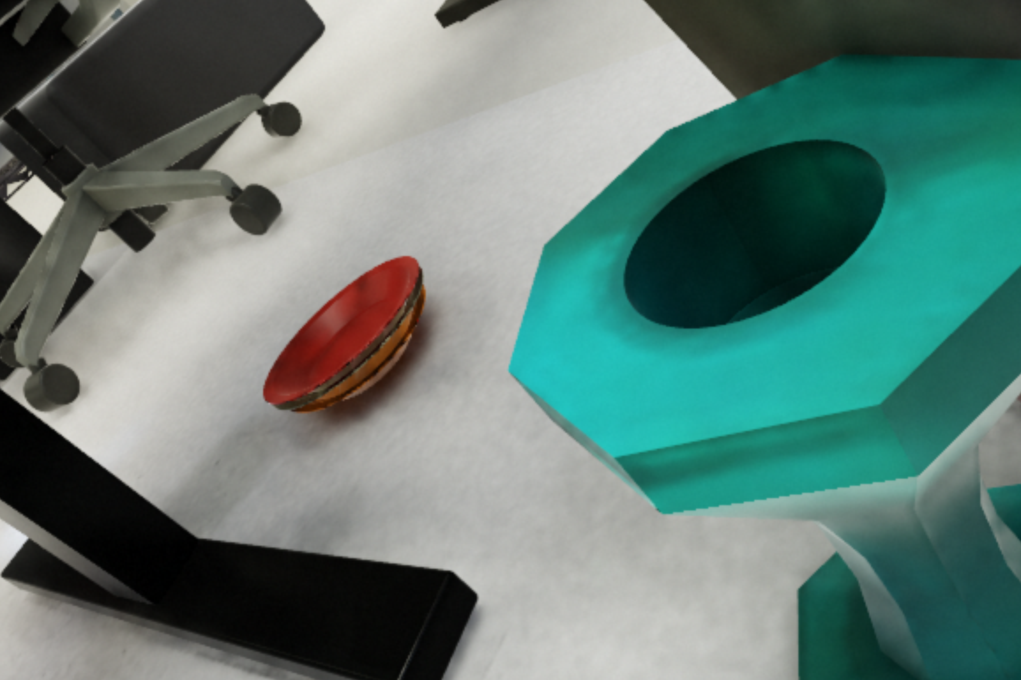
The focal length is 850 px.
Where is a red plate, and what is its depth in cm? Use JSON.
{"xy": [318, 350], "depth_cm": 78.4}
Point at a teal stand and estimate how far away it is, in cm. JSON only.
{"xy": [891, 299], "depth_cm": 16.3}
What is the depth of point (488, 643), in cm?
45.2
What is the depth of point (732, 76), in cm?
28.7
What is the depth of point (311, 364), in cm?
77.1
